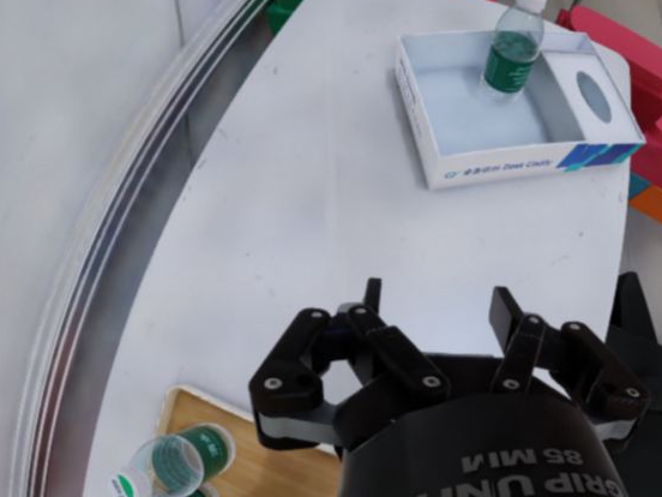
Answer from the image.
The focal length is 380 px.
Getting the TCP in line with the water bottle at x=211, y=447 takes 20.1 cm left and 19.8 cm down.
From the current fingertip position, the surface at x=469, y=325 is reached by moving 6.6 cm right, 12.5 cm down and 18.7 cm forward.
Relative to the end effector, the surface at x=198, y=292 falls on the left.
The along-axis distance from the fingertips to the water bottle at x=211, y=447 works out to 4.2 cm.
The surface at x=198, y=292 lies ahead of the gripper tips, along the gripper axis, by 19.6 cm.
